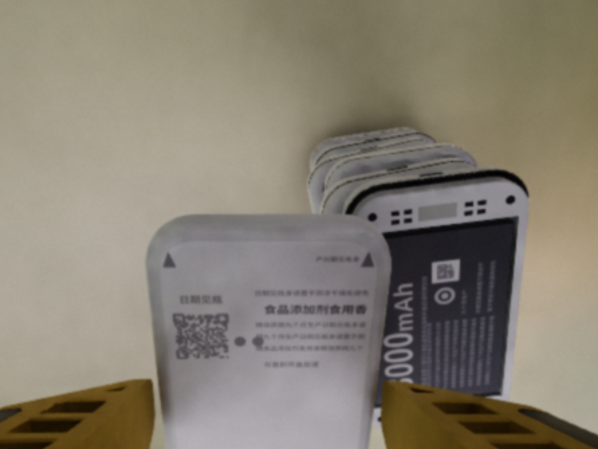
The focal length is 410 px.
farther item, the spot at (381, 197) vs the spot at (271, 401) = spot at (381, 197)
the white rounded slab located at (252, 365) distance to camera (mm) = 105
the spot at (212, 331) camera range (mm) = 100
range to the spot at (162, 280) (mm) = 94
3D distance between the spot at (381, 197) and the white rounded slab located at (252, 365) (mm) = 63
real distance the spot at (465, 379) to the spot at (271, 401) (mm) = 87
measured depth of the spot at (467, 392) (mm) = 163
line length the spot at (212, 331) to the spot at (467, 392) (mm) = 112
